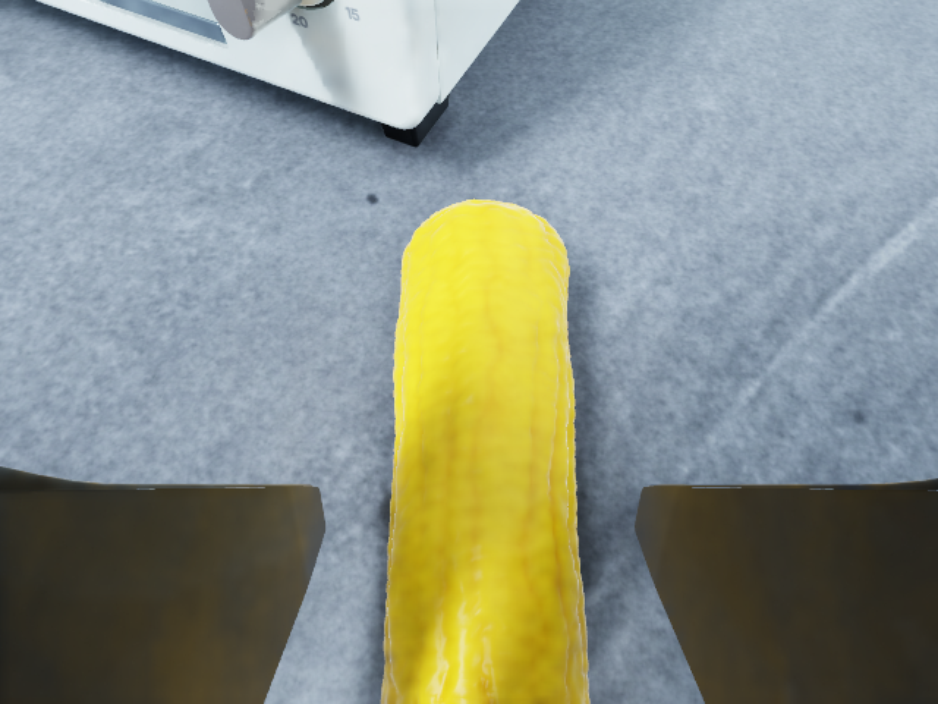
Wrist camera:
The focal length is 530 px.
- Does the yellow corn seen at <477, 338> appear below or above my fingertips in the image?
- above
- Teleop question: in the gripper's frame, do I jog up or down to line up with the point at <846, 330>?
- up
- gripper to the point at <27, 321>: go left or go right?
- left
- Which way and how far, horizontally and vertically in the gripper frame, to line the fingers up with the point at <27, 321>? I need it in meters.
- left 0.131 meters / up 0.013 meters
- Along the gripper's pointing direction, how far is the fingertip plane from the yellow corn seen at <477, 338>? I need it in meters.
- 0.015 meters
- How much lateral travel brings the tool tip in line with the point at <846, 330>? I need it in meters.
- right 0.106 meters
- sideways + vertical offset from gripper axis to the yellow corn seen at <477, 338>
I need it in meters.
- left 0.001 meters / up 0.031 meters
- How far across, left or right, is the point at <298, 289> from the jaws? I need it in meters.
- left 0.054 meters
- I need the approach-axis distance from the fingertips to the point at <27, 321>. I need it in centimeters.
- 6.0 centimeters
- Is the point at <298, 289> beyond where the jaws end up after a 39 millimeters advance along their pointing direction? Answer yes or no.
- yes
